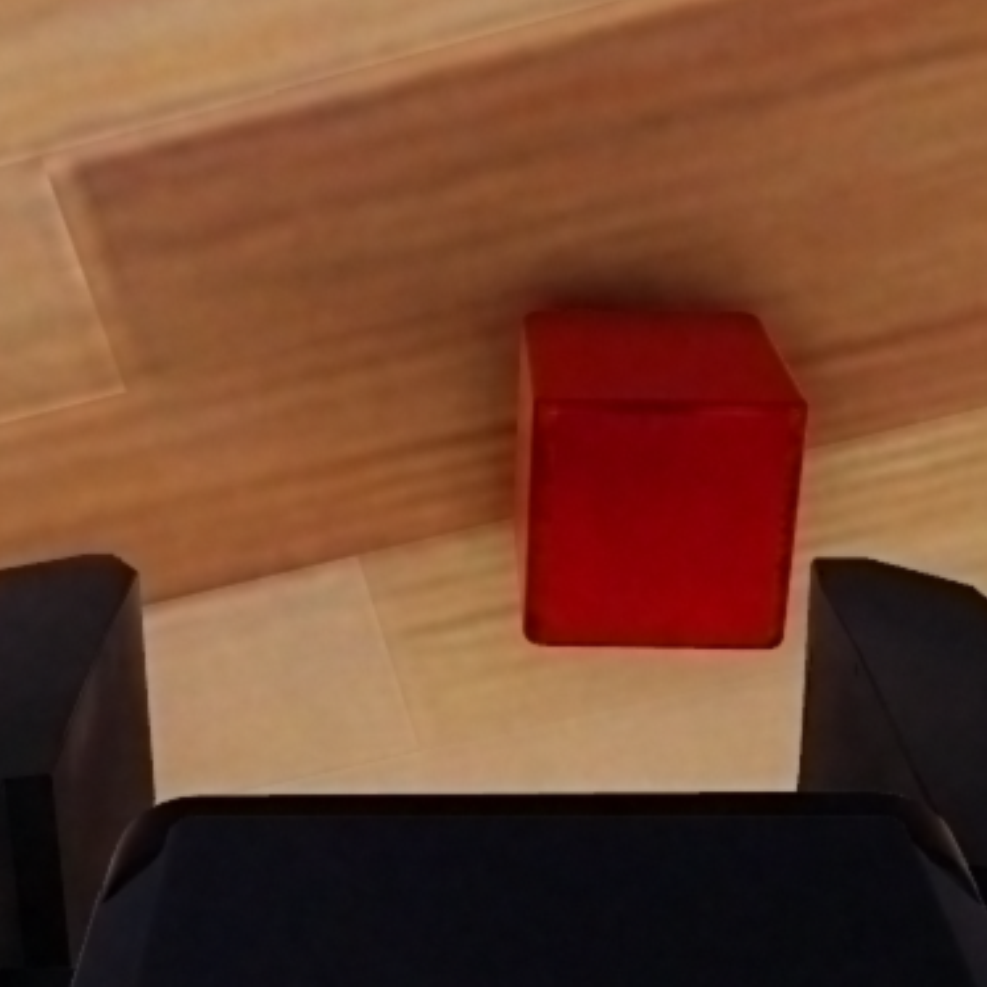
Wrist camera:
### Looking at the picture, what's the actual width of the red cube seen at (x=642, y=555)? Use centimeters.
3.2

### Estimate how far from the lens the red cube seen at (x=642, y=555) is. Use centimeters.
16.5

